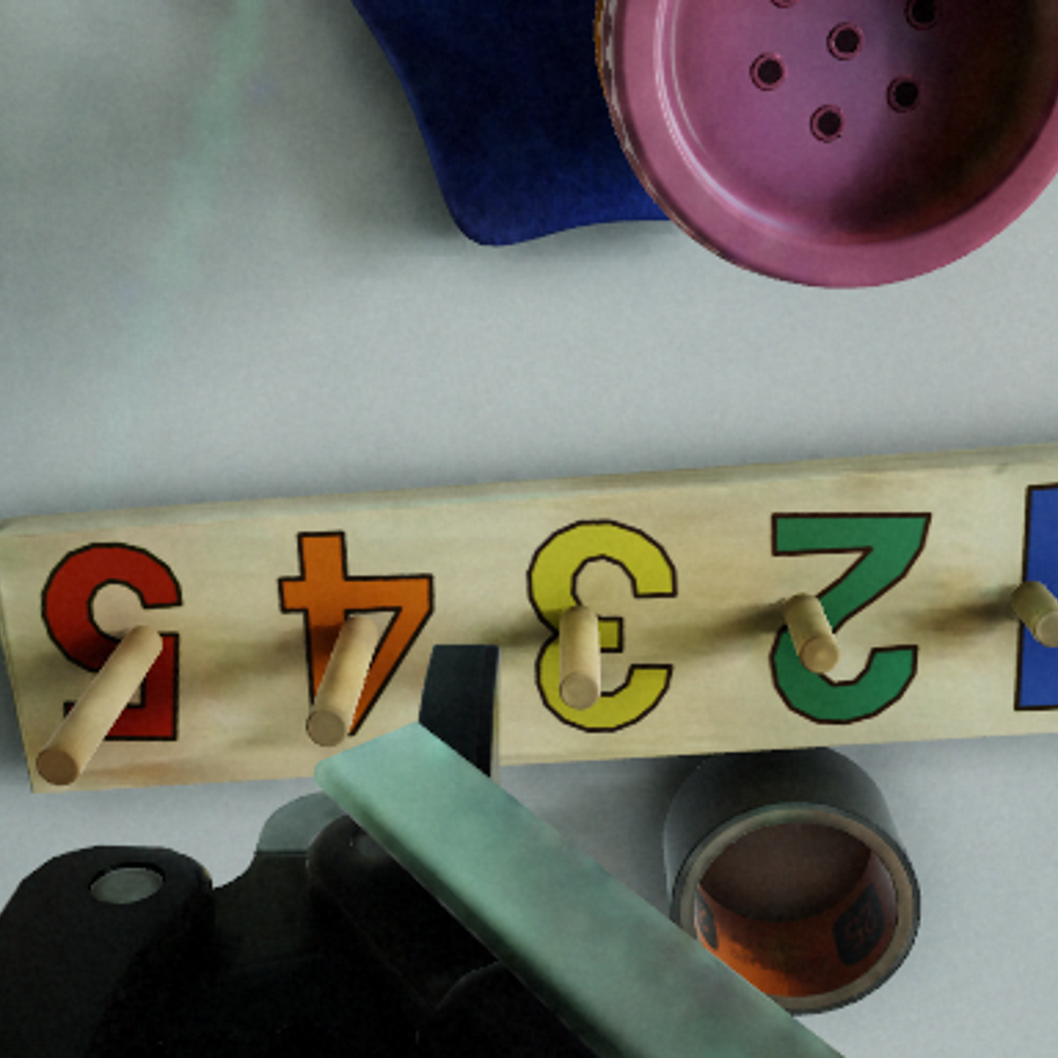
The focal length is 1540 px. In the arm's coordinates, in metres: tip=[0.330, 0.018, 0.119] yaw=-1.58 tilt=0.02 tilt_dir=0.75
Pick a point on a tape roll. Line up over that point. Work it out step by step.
Tape roll: at (698, 816)
Where the gripper would land: (724, 419)
Offset right in the picture: about -0.003 m
Offset up in the picture: about -0.072 m
Picture right, in the arm's axes = (cos(yaw), sin(yaw)) = (cos(-1.58), sin(-1.58)) = (-0.009, -1.000)
Picture up, in the arm's axes = (-sin(yaw), cos(yaw)) = (1.000, -0.009)
Move = offset right * picture right + offset up * picture up = -0.003 * (-0.009, -1.000) + (-0.072) * (1.000, -0.009) = (-0.072, 0.004) m
New position = tip + move = (0.330, 0.018) + (-0.072, 0.004) = (0.258, 0.022) m
Distance to move = sqrt((-0.072)^2 + 0.004^2) = 0.072 m
Lined up before the move (within 0.02 m)? 0.072 >= 0.02, so no
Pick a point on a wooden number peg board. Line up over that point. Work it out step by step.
Wooden number peg board: at (998, 624)
Where the gripper would land: (724, 419)
Offset right in the picture: about 0.050 m
Offset up in the picture: about -0.035 m
Picture right, in the arm's axes = (cos(yaw), sin(yaw)) = (cos(-1.58), sin(-1.58)) = (-0.009, -1.000)
Picture up, in the arm's axes = (-sin(yaw), cos(yaw)) = (1.000, -0.009)
Move = offset right * picture right + offset up * picture up = 0.050 * (-0.009, -1.000) + (-0.035) * (1.000, -0.009) = (-0.035, -0.050) m
New position = tip + move = (0.330, 0.018) + (-0.035, -0.050) = (0.295, -0.032) m
Distance to move = sqrt((-0.035)^2 + (-0.050)^2) = 0.061 m
Lined up before the move (within 0.02 m)? 0.061 >= 0.02, so no
